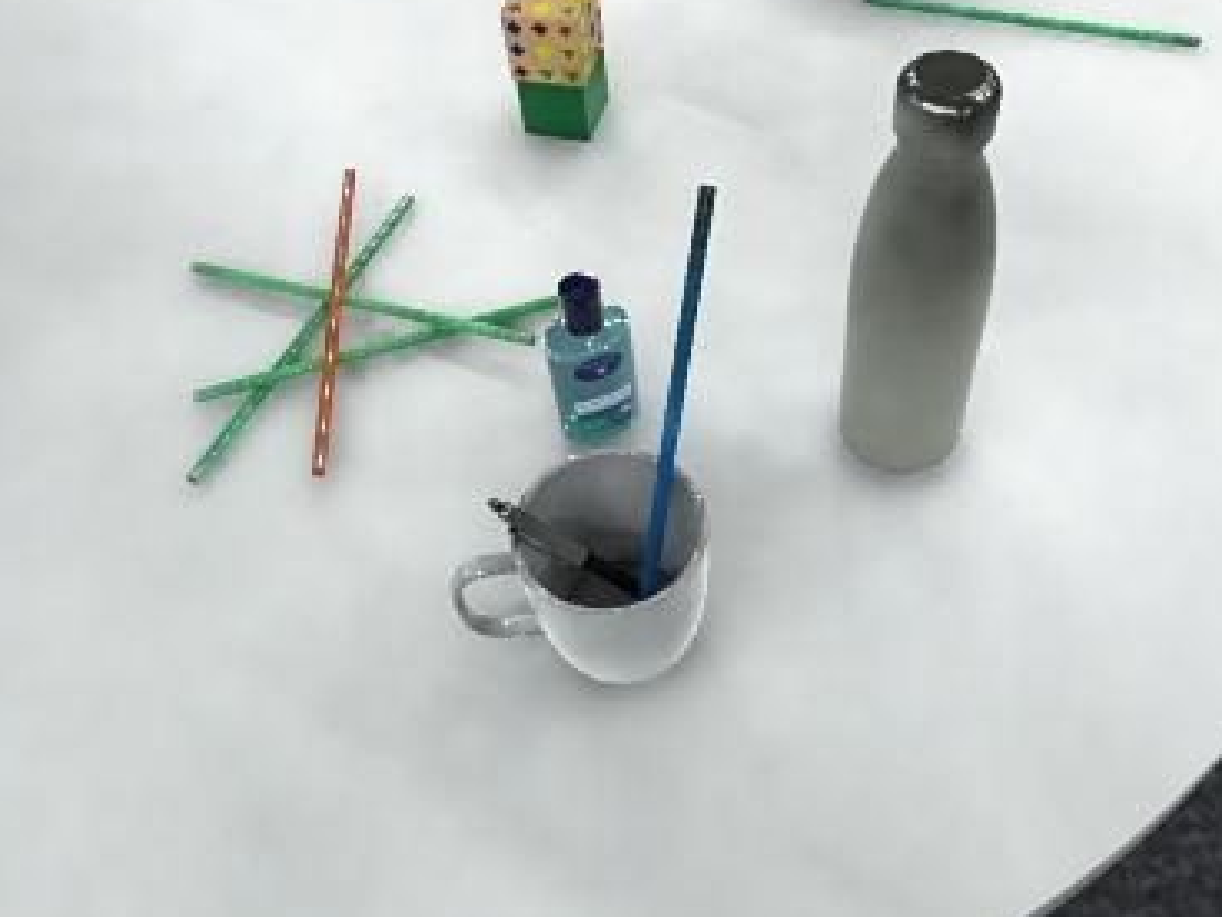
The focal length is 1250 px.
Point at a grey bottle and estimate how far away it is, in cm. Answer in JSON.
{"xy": [941, 240], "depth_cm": 56.3}
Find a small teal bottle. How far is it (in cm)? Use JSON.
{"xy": [602, 363], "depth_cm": 68.4}
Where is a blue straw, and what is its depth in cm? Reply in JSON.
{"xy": [708, 210], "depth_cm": 56.2}
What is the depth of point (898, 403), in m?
0.649
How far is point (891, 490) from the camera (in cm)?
70.3
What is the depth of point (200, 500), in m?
0.730
